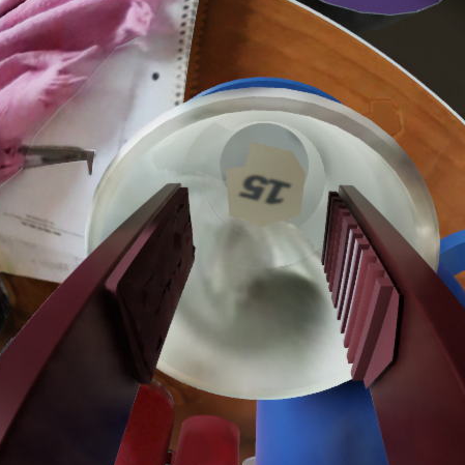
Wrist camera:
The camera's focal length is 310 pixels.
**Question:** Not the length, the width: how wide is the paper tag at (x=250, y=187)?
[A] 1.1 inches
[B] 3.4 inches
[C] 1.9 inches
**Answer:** [A] 1.1 inches

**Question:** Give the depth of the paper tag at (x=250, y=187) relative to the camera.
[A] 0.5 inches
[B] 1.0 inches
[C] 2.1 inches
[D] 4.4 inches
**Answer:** [D] 4.4 inches

